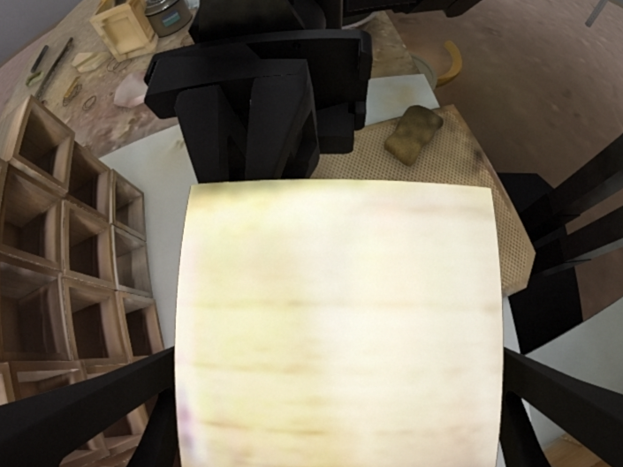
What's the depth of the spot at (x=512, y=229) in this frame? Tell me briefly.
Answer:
Roughly 37 cm from the viewpoint.
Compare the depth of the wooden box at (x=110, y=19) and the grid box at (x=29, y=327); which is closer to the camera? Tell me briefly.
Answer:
The nearer one is the grid box.
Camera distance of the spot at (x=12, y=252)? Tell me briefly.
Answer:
Looks like 19 cm.
